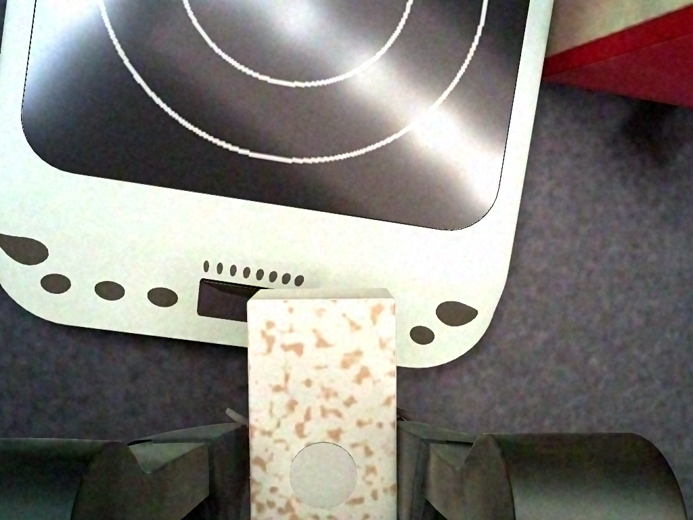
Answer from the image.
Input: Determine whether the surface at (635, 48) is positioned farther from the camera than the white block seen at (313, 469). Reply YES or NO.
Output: YES.
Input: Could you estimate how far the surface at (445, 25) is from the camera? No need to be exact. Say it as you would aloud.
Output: Seventeen centimetres.
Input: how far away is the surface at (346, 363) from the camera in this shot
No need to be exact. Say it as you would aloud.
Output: Thirteen centimetres.
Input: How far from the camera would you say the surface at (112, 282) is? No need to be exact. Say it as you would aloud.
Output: Seventeen centimetres.
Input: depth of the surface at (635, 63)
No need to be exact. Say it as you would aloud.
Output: Seventeen centimetres.
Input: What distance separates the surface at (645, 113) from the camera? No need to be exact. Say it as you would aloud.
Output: Twenty-two centimetres.
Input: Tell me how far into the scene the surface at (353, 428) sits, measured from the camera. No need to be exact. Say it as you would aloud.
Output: Thirteen centimetres.
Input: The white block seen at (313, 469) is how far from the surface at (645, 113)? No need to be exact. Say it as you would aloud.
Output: Seventeen centimetres.
